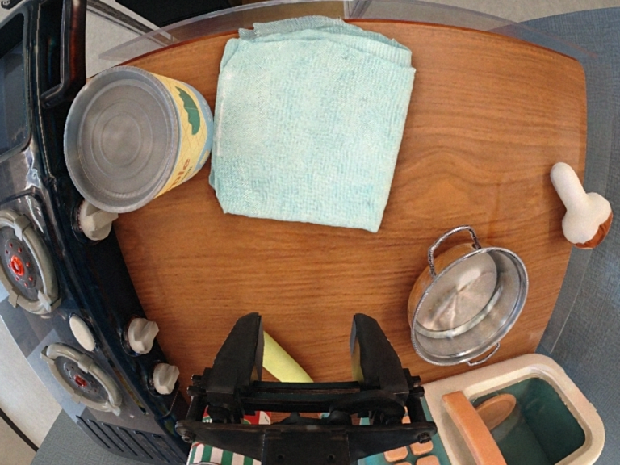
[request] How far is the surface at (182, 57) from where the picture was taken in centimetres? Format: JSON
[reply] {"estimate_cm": 13.8}
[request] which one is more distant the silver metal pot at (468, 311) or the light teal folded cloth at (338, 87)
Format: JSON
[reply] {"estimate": "silver metal pot"}
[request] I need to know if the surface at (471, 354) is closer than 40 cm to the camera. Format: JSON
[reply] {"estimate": true}
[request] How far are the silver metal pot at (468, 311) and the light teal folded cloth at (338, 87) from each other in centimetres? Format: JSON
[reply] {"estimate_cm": 19.6}
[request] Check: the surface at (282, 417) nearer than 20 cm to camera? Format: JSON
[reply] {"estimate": false}
